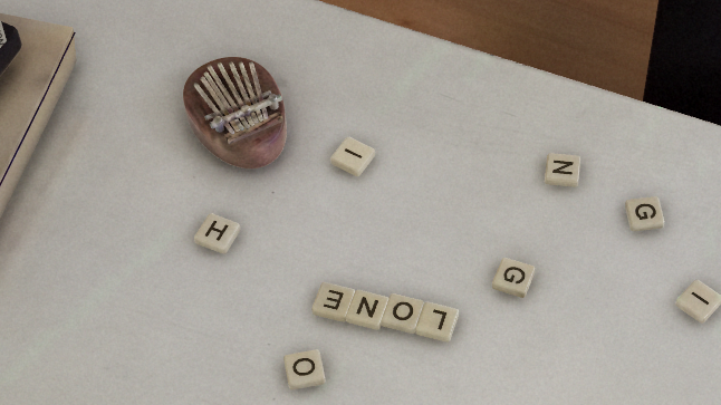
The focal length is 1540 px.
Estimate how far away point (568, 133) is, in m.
0.896
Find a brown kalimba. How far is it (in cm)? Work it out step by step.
Location: (221, 103)
Edges: (189, 125), (283, 102)
Span in the image = sqrt((283 - 189)**2 + (125 - 102)**2) = 97 px
Actual span ~ 5.5 cm
Distance = focal length * actual span / span in the image = 1540 * 5.5 / 97 = 87.3 cm
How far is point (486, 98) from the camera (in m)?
0.906
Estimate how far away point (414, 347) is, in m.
0.823
